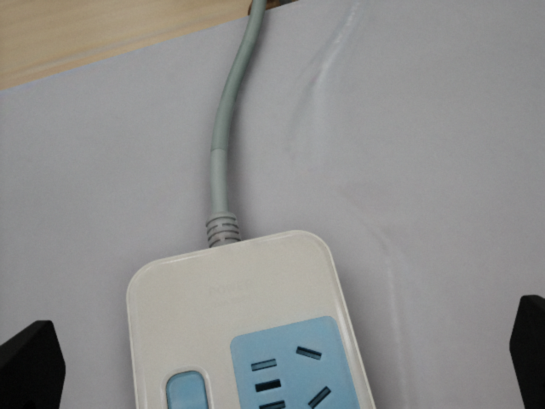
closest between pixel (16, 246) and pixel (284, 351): pixel (284, 351)
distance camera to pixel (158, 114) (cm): 27.6
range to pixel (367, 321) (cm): 22.2
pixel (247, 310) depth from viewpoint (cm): 19.4
